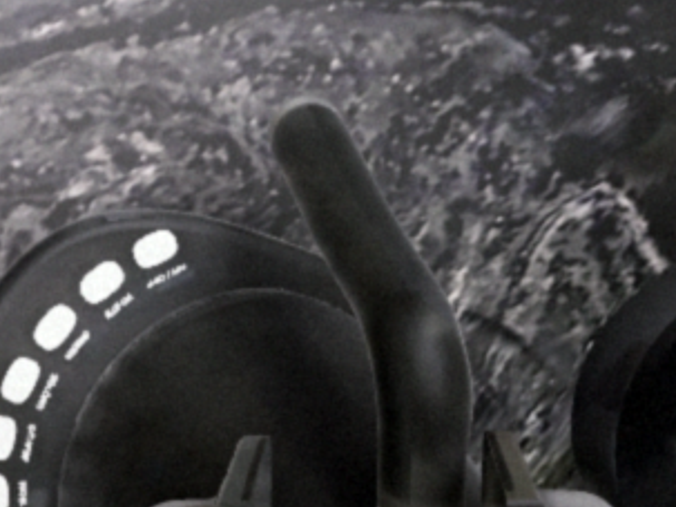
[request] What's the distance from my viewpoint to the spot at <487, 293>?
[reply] 0.413 m.
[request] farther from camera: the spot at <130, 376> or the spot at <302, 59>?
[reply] The spot at <302, 59>.
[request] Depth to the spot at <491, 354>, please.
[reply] 0.419 m.
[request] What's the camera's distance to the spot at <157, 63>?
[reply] 0.349 m.
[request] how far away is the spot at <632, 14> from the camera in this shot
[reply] 0.415 m.
